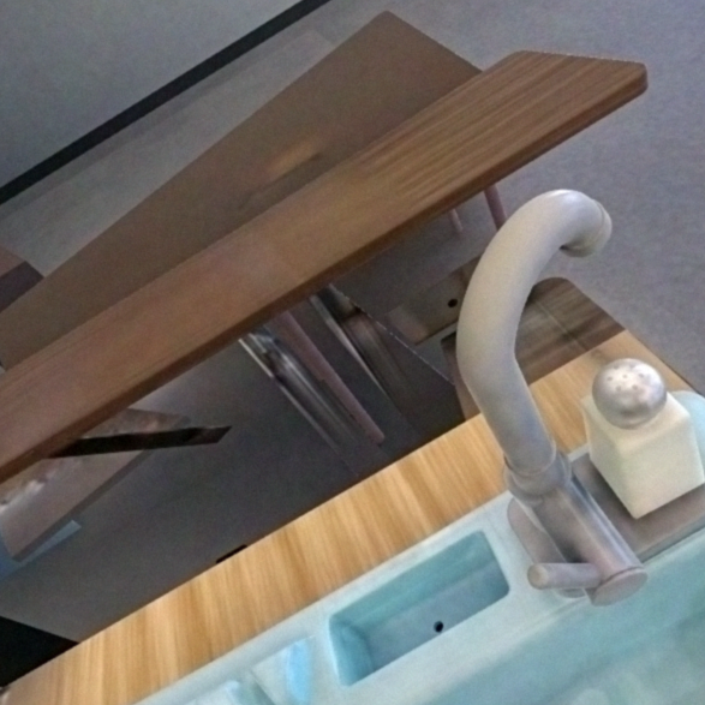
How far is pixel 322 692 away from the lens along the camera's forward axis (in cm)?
27.7

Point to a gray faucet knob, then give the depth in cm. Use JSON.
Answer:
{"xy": [541, 579], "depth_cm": 19.0}

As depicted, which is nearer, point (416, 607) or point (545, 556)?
point (545, 556)

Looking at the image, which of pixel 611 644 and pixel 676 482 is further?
pixel 611 644

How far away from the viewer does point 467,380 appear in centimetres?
18.4

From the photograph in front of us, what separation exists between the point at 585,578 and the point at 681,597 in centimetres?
9.9

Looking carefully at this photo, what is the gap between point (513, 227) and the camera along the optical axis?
6.90 inches

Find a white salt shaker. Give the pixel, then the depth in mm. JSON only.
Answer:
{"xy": [639, 462], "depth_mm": 219}

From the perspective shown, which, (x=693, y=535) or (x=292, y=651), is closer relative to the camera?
(x=693, y=535)

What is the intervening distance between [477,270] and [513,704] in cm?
22.2

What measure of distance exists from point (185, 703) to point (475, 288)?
0.275 metres

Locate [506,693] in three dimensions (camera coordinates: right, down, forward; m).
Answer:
(0.073, 0.161, 0.267)

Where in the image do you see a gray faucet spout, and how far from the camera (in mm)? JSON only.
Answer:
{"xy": [584, 231], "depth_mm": 190}

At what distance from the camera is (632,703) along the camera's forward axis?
265 millimetres

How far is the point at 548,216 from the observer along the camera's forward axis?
0.176 meters

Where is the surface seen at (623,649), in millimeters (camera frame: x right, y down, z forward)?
(133, 144, 272)

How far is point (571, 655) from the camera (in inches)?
10.38

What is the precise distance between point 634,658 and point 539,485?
12.1 centimetres

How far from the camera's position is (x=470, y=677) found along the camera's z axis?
0.255 meters

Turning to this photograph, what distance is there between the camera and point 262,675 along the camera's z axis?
0.275m
